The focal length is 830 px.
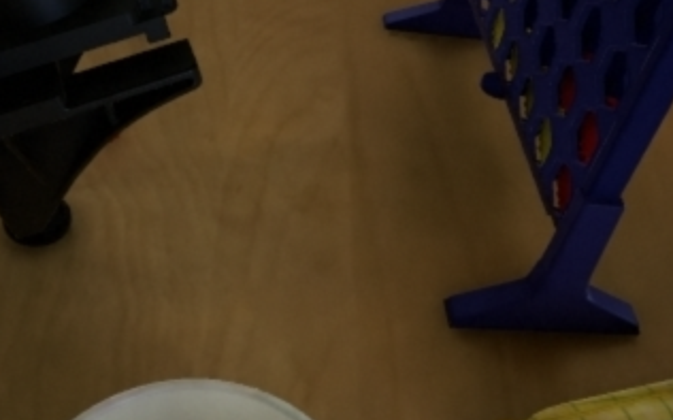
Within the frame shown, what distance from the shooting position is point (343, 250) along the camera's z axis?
0.429m

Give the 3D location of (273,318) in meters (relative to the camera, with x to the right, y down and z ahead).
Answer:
(-0.030, 0.051, 0.390)

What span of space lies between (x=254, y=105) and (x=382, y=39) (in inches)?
4.95

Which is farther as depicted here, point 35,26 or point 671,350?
point 671,350

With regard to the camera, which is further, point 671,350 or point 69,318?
point 671,350

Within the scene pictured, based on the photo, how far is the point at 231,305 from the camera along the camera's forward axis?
39.1 cm

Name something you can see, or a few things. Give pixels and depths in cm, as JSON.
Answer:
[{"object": "blue gameboard", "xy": [642, 26], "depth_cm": 35.2}]

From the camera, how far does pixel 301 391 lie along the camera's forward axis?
364mm

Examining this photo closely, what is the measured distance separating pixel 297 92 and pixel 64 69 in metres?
0.171

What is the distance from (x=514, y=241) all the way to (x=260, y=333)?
6.17 inches

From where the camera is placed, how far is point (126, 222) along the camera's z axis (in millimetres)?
418

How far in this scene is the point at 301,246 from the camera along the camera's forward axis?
0.426 metres

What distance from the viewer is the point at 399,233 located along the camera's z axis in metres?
0.445

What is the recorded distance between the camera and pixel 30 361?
35.2 centimetres

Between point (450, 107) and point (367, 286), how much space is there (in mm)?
171

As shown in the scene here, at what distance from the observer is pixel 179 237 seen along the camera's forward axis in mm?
416

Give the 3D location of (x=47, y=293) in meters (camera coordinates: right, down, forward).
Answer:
(-0.132, 0.038, 0.379)
